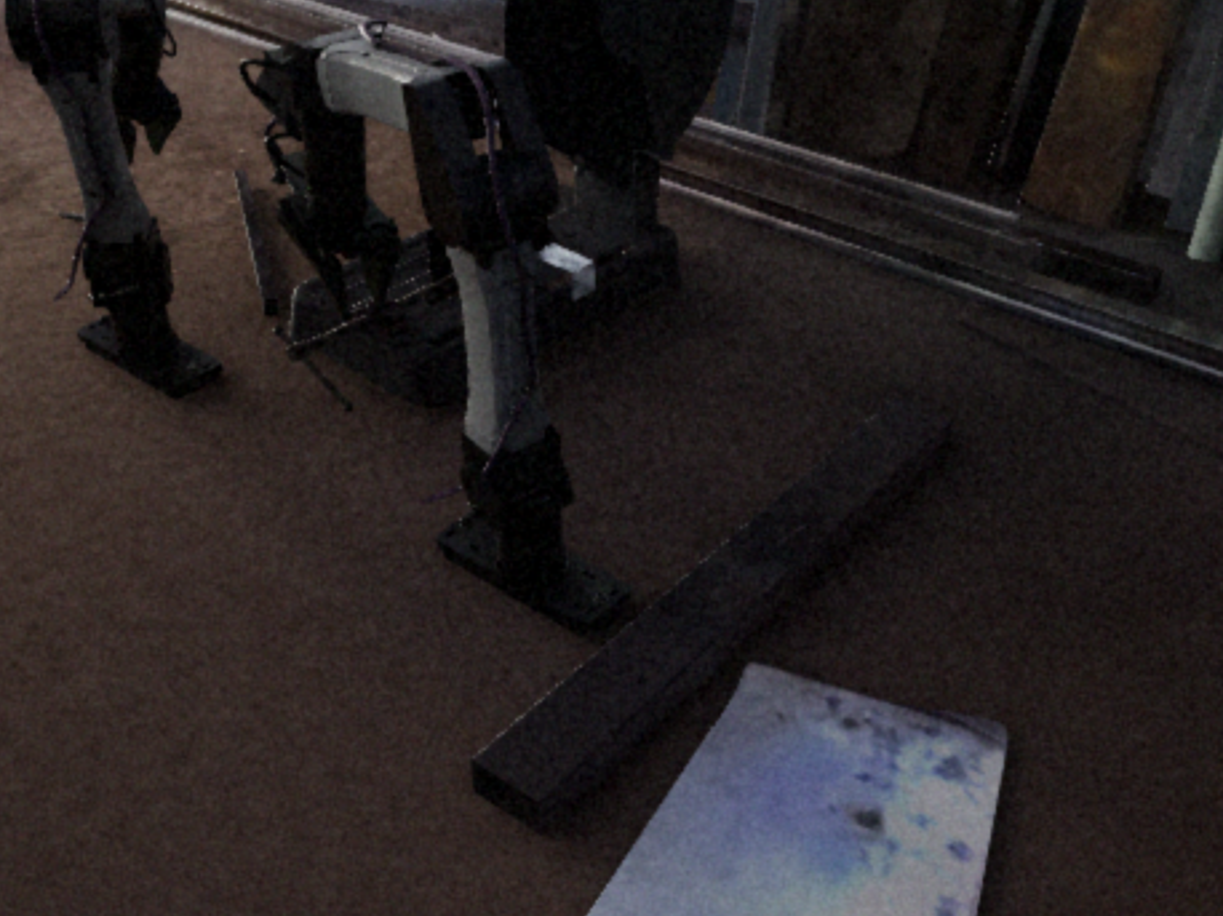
(1) I'd like to know the width of the dark steel beam at <901, 436>. (Unit: m) Tell me briefly.
Solution: The dark steel beam at <901, 436> is roughly 0.08 meters across.
(2) What's the z-distance of the long square tube at <1120, 276> from the camera in m? Use a full sentence.
Solution: The long square tube at <1120, 276> appears at a camera distance of 1.72 meters.
(3) please estimate depth for the chop saw at <602, 17>
(Unit: m) Use a full sentence.
Solution: The photo places the chop saw at <602, 17> at a depth of 1.41 meters.
(4) If I drew a straight line from the chop saw at <602, 17> to the long square tube at <1120, 276>, how long would it be in m? Reply in plain English.
Solution: Straight-line distance, the chop saw at <602, 17> to the long square tube at <1120, 276>: 0.76 meters.
